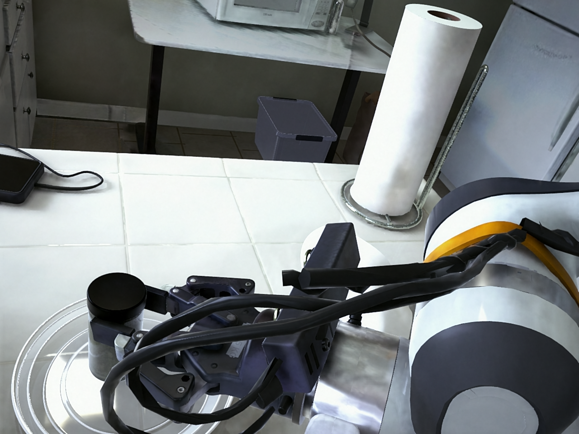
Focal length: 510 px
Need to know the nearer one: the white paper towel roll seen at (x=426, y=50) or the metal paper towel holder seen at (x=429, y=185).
In this photo, of the white paper towel roll seen at (x=426, y=50) and the metal paper towel holder seen at (x=429, y=185), the one closer to the camera is the white paper towel roll.
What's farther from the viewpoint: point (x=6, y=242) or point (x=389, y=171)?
Between point (x=6, y=242) and point (x=389, y=171), the greater distance from the camera belongs to point (x=389, y=171).
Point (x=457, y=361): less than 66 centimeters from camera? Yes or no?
Yes.
